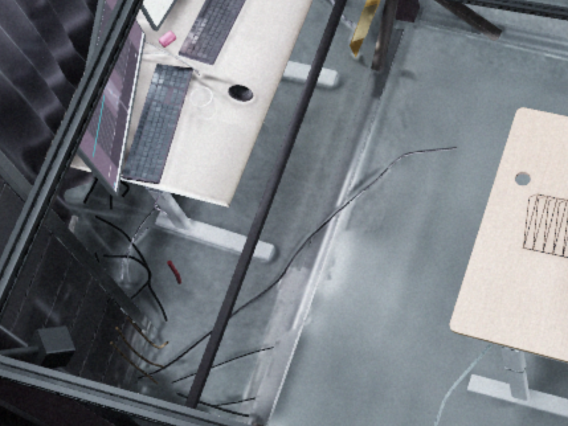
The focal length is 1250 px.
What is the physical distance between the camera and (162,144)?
4203mm

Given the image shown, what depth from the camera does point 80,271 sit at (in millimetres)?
4114

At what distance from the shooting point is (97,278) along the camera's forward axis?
4.231m

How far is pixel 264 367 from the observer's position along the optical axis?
4607mm

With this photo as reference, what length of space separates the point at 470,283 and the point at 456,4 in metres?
1.428

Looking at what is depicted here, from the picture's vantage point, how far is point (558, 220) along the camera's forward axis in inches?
153.34

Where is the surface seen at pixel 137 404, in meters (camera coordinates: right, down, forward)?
(-0.289, 0.376, 2.472)

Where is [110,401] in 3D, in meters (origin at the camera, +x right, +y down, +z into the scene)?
(-0.341, 0.371, 2.473)

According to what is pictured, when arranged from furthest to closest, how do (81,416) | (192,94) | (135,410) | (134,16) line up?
(192,94)
(81,416)
(134,16)
(135,410)

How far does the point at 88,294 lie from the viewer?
4202 mm

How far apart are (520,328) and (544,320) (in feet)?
0.249

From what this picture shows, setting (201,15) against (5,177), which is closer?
(5,177)

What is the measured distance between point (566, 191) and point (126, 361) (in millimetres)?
1724

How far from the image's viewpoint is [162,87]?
4285mm

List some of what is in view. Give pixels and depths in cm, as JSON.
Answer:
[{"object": "keyboard", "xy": [162, 98], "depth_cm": 426.3}]

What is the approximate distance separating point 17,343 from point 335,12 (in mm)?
1656

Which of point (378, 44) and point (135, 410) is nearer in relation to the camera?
point (135, 410)

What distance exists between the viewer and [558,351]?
3.726m
